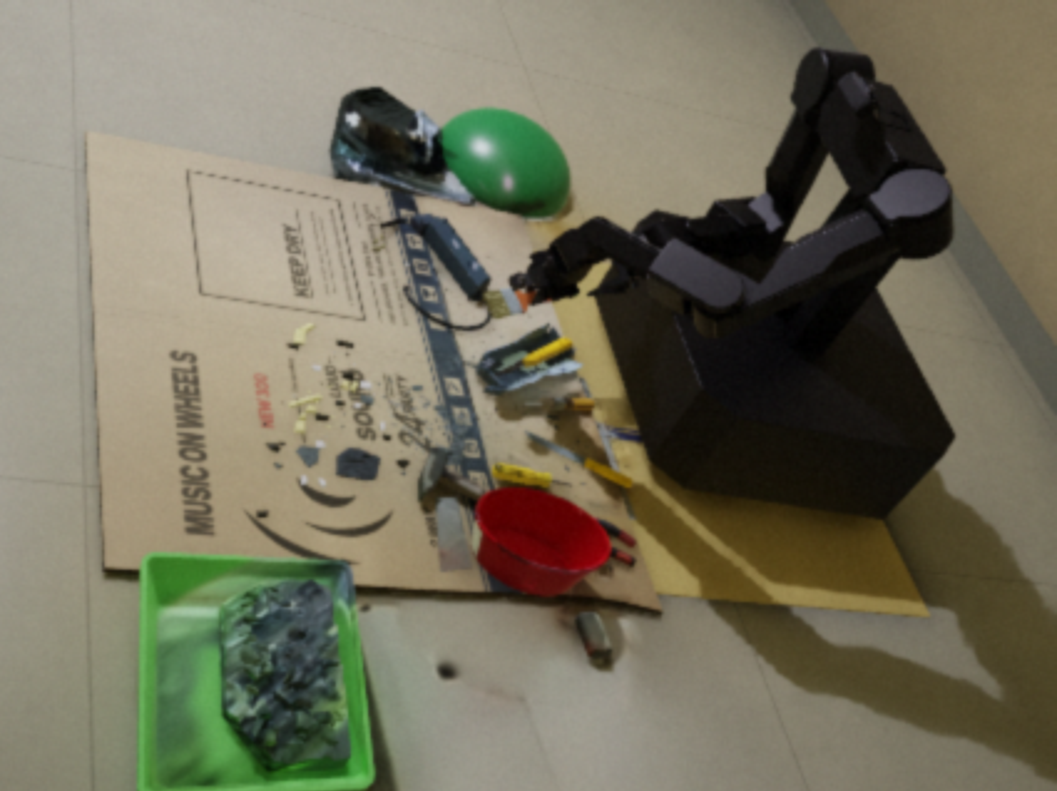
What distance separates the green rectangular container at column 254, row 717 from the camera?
2.02 m

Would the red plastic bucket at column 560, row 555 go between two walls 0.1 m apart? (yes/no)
no

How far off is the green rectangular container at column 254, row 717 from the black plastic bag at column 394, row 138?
1.62 m

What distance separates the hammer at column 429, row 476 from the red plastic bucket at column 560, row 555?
0.28 m

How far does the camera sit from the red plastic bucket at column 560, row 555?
2.51 m

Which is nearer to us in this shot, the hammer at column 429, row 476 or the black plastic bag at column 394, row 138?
the hammer

